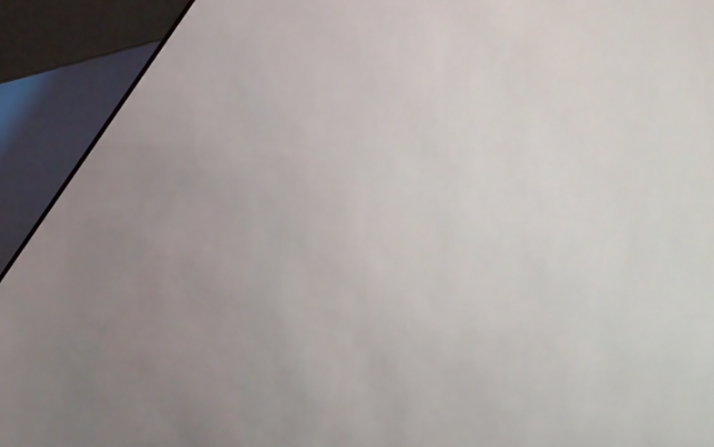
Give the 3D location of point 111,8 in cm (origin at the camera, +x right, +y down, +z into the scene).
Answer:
(-17.4, -15.2, 75.6)

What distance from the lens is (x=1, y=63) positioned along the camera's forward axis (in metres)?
0.759

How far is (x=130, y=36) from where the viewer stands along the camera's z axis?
2.490 ft

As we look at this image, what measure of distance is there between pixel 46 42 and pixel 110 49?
0.045 m

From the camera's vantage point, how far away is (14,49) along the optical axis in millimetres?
758

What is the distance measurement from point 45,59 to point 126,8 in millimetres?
69

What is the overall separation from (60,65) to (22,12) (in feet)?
0.147

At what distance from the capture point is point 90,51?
2.491 feet

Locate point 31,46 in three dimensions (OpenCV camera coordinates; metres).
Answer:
(-0.232, -0.126, 0.758)

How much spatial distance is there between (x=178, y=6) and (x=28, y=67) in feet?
0.381

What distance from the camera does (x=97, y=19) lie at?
0.757 metres

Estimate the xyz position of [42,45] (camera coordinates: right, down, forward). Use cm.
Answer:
(-22.4, -12.6, 75.8)

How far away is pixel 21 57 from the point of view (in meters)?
0.759

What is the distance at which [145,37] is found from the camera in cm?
75.9

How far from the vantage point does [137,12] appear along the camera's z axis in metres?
0.757

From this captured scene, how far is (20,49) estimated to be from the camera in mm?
758
